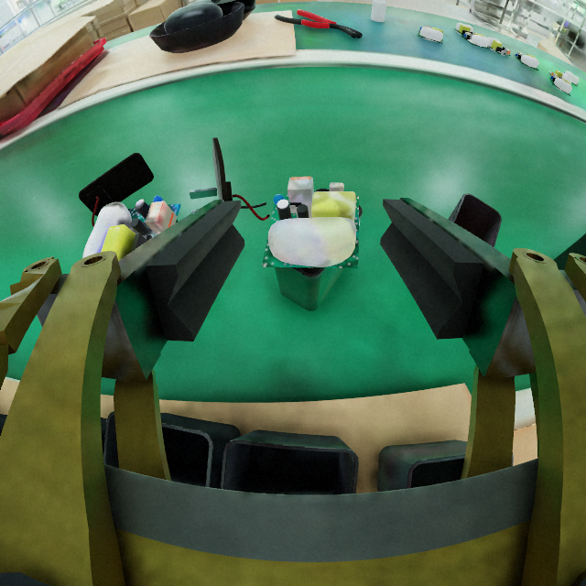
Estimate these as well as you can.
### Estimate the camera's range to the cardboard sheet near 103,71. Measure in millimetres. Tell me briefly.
It's roughly 365 millimetres from the lens.

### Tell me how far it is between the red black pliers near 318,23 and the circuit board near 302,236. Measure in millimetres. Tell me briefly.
Looks like 471 millimetres.

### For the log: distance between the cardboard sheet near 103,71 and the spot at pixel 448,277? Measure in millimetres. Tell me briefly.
Approximately 636 millimetres.

